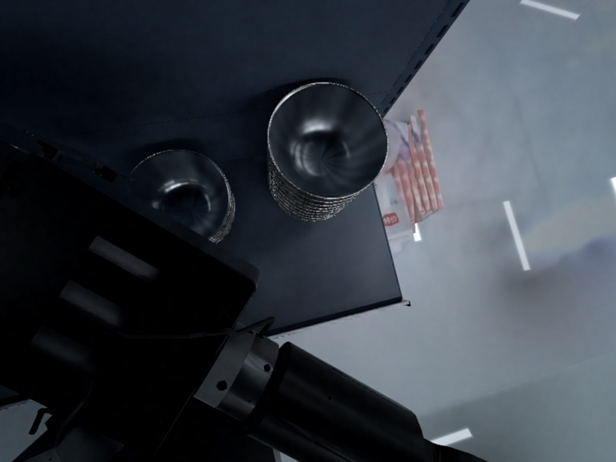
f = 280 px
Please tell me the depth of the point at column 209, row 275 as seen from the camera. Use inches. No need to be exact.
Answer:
5 inches
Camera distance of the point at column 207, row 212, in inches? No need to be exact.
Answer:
17 inches
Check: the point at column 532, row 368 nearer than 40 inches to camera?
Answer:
nope
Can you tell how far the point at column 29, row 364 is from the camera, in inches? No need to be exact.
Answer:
5 inches
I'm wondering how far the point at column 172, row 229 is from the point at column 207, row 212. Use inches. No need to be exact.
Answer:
12 inches
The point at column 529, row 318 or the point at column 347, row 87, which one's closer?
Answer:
the point at column 347, row 87
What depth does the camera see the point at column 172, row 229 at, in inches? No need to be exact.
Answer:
6 inches
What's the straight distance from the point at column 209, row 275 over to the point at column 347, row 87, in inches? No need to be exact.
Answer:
11 inches
